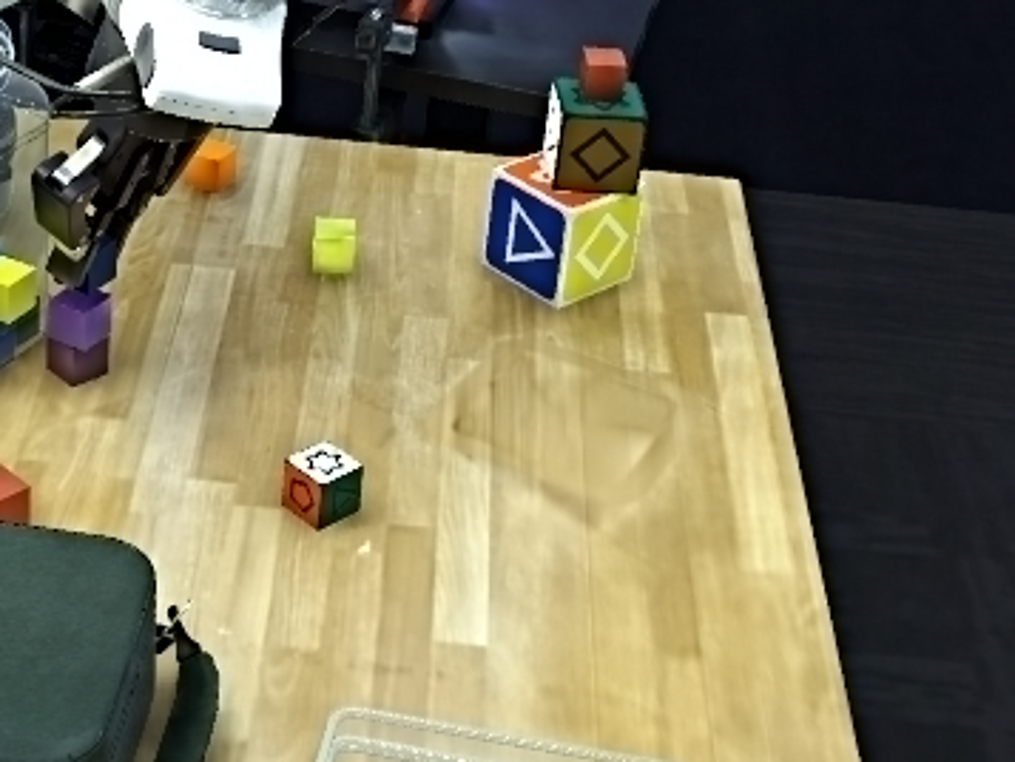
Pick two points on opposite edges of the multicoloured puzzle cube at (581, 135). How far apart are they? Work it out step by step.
Real size: about 6.4 cm
Opposite edges: (546, 132), (645, 141)
Apparent size = sqrt((645 - 546)^2 + (141 - 132)^2) = 99 px
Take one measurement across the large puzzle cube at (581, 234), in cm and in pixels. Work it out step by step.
Real size: about 9.6 cm
Opposite edges: (486, 220), (636, 243)
Apparent size = sqrt((636 - 486)^2 + (243 - 220)^2) = 152 px
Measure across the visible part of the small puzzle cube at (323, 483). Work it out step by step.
Real size: about 4.8 cm
Opposite edges: (281, 505), (360, 465)
Apparent size = sqrt((360 - 281)^2 + (505 - 465)^2) = 89 px
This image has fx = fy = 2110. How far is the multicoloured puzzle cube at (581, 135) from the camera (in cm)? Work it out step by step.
Distance from the camera = focal length * real size / apparent size = 2110 * 6.4 / 99 = 136.4 cm
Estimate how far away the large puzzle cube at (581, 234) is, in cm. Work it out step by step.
Distance from the camera = focal length * real size / apparent size = 2110 * 9.6 / 152 = 133.3 cm
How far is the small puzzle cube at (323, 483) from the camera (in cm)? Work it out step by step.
Distance from the camera = focal length * real size / apparent size = 2110 * 4.8 / 89 = 113.8 cm
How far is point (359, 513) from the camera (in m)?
1.108
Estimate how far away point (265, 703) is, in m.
0.972
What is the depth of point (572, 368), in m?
1.256
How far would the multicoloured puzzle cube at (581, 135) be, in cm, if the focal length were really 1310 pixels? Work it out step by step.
Distance from the camera = focal length * real size / apparent size = 1310 * 6.4 / 99 = 84.7 cm
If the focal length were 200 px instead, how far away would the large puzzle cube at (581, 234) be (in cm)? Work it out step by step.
Distance from the camera = focal length * real size / apparent size = 200 * 9.6 / 152 = 12.6 cm
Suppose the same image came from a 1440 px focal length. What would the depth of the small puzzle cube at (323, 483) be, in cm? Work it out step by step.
Distance from the camera = focal length * real size / apparent size = 1440 * 4.8 / 89 = 77.7 cm
